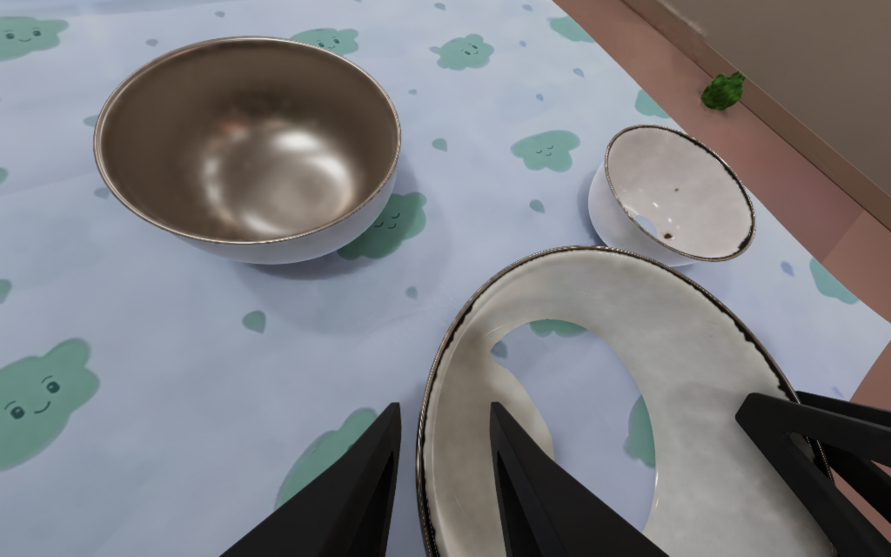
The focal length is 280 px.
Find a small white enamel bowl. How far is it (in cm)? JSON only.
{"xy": [653, 164], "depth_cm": 22.5}
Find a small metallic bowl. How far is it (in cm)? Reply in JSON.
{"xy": [270, 185], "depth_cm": 18.3}
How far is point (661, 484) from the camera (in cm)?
15.9
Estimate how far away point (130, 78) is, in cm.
13.2
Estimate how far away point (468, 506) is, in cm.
14.4
